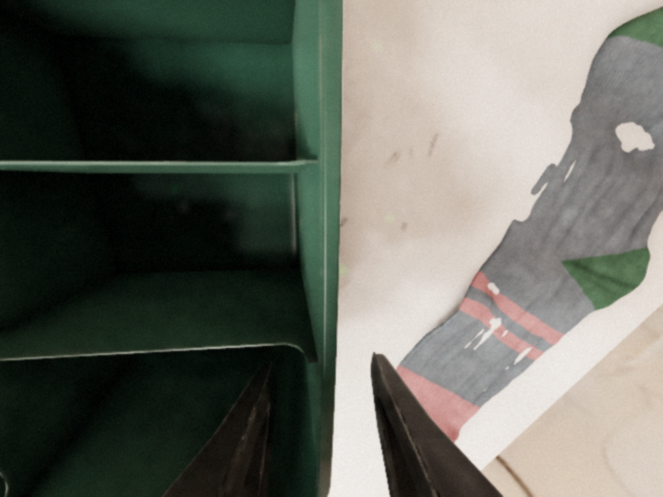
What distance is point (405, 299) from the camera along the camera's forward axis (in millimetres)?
158

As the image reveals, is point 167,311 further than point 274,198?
No

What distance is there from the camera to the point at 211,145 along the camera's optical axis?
0.398 feet

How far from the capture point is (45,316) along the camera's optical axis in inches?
3.71

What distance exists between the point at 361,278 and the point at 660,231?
0.677ft

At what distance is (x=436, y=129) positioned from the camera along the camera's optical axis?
130mm

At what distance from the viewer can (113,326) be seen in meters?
0.088

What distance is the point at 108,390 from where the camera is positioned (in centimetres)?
12.8

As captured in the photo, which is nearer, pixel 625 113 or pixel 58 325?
pixel 58 325

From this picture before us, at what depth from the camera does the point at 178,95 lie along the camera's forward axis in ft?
0.375

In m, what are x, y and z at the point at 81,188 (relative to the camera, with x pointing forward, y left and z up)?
(0.116, 0.122, 0.029)

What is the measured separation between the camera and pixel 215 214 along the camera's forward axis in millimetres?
131

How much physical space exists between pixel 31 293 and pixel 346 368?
0.166m

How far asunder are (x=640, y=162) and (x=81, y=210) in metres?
0.312

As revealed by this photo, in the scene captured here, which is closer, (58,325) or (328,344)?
(328,344)

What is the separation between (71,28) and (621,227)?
1.016ft

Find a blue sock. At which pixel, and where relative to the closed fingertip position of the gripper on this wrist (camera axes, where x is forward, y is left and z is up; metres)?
[604, 186], offset (0.048, -0.168, 0.086)

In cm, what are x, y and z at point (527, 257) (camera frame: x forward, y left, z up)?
(15.2, -12.6, -0.6)
